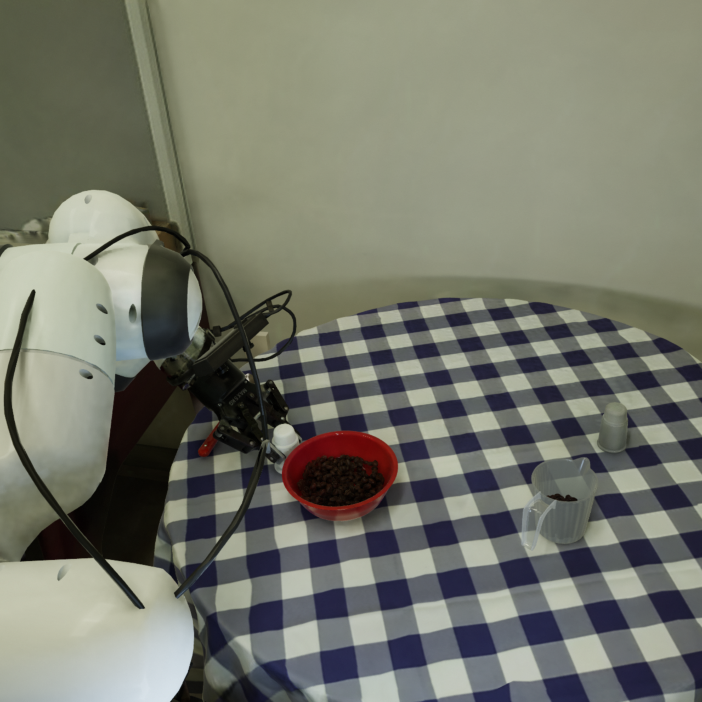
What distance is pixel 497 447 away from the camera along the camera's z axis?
4.165 feet

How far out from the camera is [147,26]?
1.618 m

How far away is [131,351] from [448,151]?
103.6 centimetres

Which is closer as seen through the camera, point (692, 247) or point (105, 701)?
point (105, 701)

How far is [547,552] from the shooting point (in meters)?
1.092

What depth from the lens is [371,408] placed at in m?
1.371

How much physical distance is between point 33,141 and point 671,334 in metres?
1.426

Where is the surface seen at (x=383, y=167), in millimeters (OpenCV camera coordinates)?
(66, -370, 1690)

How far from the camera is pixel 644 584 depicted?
3.402 feet

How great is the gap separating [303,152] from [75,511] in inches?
32.69

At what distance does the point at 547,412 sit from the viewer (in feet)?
4.363

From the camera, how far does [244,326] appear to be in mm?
1206

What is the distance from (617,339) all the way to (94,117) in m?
1.152

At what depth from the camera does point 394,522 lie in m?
1.156

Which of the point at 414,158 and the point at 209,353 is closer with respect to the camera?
the point at 209,353

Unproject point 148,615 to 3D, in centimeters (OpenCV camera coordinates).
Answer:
(-12.6, 16.5, 52.2)

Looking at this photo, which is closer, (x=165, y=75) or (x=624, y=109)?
(x=624, y=109)
